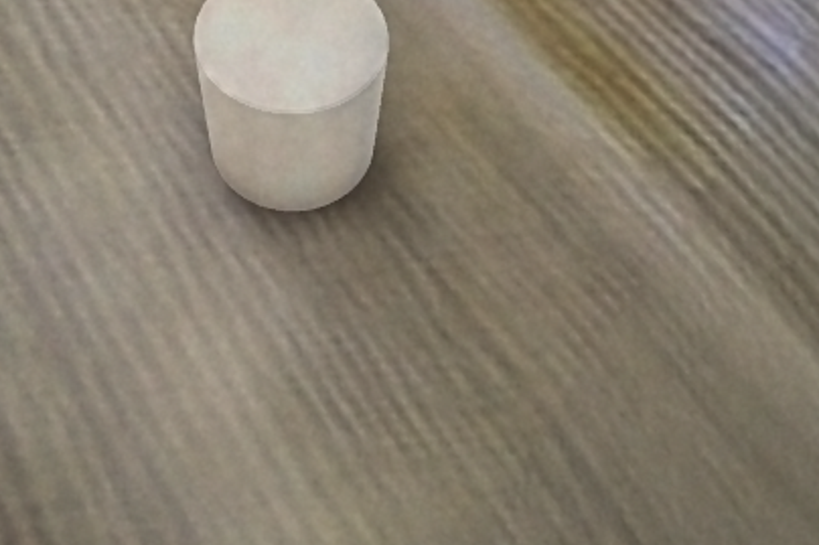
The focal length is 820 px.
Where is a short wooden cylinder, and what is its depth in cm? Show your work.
Position in the image: (303, 31)
Edge pixels: (201, 87), (383, 87)
Size in the image = 383 - 201 = 182 px
Physical size ≈ 2.7 cm
Depth = focal length × physical size / size in the image = 820 × 2.7 / 182 = 12.2 cm
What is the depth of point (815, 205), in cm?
15.2
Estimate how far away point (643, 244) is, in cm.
14.5
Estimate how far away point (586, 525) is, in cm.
12.0
